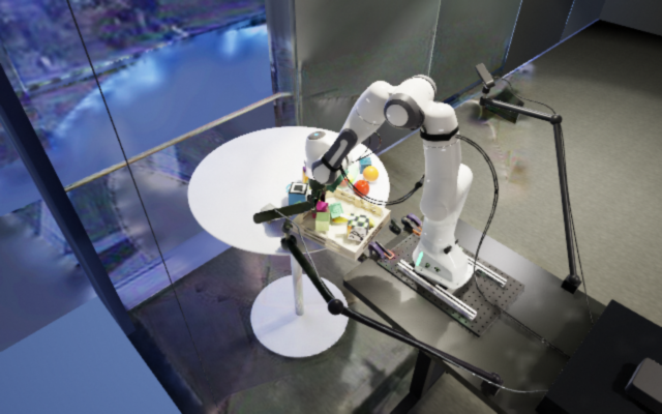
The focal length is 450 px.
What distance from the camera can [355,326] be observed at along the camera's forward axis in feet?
8.965

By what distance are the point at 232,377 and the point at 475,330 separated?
1.510 m

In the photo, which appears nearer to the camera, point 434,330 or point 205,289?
point 434,330

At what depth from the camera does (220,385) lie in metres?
2.454

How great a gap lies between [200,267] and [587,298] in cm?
232.2

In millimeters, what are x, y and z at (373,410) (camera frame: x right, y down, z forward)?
(225, 1063, 2360)

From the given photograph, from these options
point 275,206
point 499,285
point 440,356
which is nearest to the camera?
point 440,356

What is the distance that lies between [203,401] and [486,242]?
5.492 feet

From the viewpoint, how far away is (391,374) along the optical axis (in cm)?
250.8

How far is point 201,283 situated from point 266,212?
1857mm

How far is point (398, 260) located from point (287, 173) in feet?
2.286

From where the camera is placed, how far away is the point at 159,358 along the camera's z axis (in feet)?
8.429

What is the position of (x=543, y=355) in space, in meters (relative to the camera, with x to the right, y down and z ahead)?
(0.691, 0.482, 1.466)

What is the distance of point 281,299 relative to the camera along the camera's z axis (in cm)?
286.1

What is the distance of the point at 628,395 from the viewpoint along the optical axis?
1269mm

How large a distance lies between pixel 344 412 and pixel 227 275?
1.184 m

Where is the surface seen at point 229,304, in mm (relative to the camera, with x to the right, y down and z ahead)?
(-642, 616, 2844)

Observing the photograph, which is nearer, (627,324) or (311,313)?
(627,324)

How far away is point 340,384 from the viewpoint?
246.2cm

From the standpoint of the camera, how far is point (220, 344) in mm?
2639

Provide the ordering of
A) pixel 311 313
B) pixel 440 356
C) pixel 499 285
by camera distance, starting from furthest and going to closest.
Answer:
pixel 311 313, pixel 499 285, pixel 440 356

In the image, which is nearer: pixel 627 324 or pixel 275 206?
pixel 627 324

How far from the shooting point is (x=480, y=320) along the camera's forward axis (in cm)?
154.8
